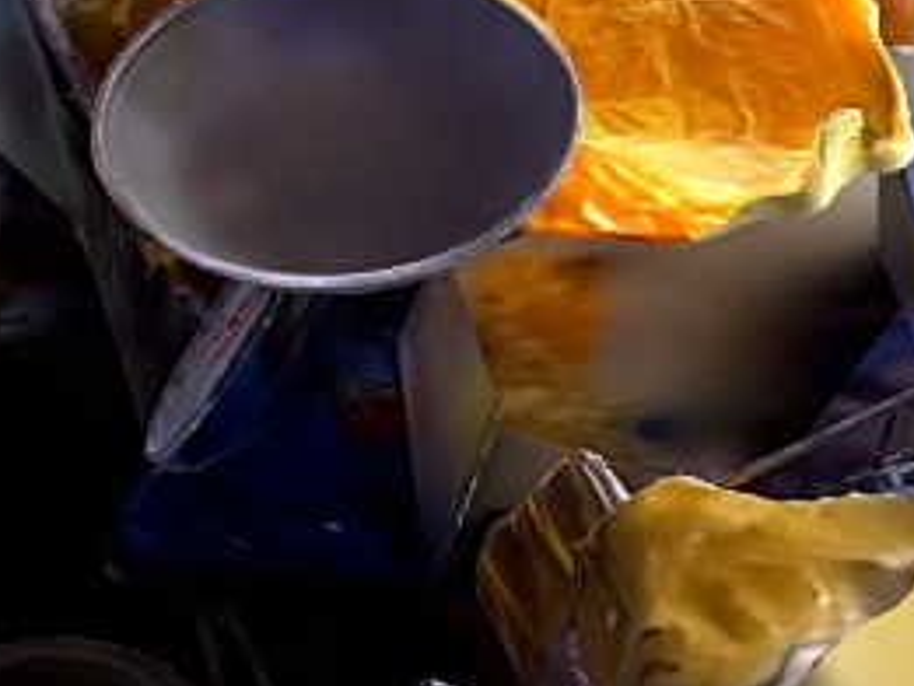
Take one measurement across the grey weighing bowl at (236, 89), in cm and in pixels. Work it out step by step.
True span ~ 26.4 cm
Edge pixels: (98, 169), (577, 83)
Span in the image = sqrt((577 - 98)**2 + (169 - 83)**2) = 487 px
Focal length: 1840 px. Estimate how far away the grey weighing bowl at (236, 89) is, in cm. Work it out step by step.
Depth = focal length * true span / span in the image = 1840 * 26.4 / 487 = 99.7 cm
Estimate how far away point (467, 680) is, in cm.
112.3
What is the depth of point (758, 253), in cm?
145.1
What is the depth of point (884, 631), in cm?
72.5
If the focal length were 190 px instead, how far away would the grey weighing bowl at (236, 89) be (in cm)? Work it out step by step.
Depth = focal length * true span / span in the image = 190 * 26.4 / 487 = 10.3 cm
